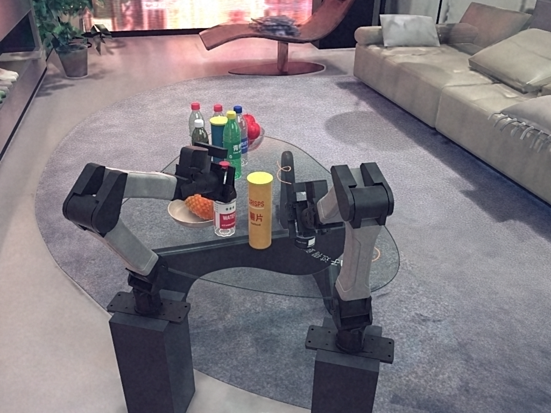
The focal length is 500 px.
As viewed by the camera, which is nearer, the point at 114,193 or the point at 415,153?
the point at 114,193

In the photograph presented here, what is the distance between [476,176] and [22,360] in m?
2.276

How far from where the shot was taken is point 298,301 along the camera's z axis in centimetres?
182.1

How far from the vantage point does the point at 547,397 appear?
1.480 meters

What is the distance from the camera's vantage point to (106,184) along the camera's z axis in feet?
3.175

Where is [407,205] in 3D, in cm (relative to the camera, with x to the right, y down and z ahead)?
(63.8, -0.4, 242.0)

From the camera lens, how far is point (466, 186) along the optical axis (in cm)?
259.7

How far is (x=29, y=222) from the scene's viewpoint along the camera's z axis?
2.254 m

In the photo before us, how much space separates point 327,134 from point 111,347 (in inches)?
77.89

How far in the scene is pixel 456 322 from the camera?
174.0cm

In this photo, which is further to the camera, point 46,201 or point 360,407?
point 46,201

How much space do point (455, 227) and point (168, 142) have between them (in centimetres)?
171.1

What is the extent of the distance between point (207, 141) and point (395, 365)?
0.992 meters

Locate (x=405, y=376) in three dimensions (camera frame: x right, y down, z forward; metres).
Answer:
(0.398, 0.522, 1.537)

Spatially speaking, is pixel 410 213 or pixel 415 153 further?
pixel 415 153

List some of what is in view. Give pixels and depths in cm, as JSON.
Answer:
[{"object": "yellow lidded chip can", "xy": [258, 223], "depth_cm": 141.1}, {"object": "red capped water bottle", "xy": [227, 227], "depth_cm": 144.0}]

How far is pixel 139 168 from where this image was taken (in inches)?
107.33

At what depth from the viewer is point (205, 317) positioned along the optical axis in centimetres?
174.8
